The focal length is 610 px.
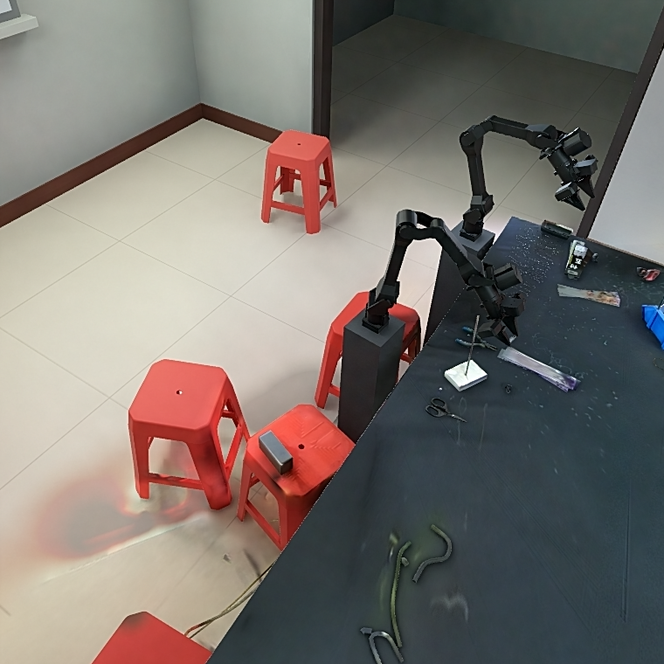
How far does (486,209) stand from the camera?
2134 mm

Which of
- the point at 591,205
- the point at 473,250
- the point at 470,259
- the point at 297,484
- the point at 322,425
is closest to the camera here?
the point at 470,259

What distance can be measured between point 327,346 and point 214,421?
0.576 metres

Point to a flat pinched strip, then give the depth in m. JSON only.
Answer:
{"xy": [606, 300], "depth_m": 2.027}

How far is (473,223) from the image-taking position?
218.1 centimetres

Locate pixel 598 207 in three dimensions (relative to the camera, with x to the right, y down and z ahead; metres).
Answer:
(1.412, -0.661, 3.234)

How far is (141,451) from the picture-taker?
208.5 cm

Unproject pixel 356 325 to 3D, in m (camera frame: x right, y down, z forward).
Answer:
(0.078, -0.020, 1.910)

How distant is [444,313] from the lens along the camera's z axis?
2.481 m

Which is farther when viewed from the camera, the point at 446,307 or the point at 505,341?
the point at 446,307

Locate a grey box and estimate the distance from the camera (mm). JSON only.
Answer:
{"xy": [272, 446], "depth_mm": 1865}

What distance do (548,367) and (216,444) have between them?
109.9 cm

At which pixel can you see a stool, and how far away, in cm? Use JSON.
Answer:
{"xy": [168, 413], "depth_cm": 201.1}

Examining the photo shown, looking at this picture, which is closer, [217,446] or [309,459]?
[309,459]

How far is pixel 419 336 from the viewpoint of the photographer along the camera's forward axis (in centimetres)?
245.3

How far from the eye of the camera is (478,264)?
1.707m

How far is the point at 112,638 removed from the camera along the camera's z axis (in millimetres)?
1521

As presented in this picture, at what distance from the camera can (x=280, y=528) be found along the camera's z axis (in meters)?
1.954

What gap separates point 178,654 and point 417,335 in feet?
4.589

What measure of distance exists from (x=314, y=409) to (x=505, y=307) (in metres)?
0.718
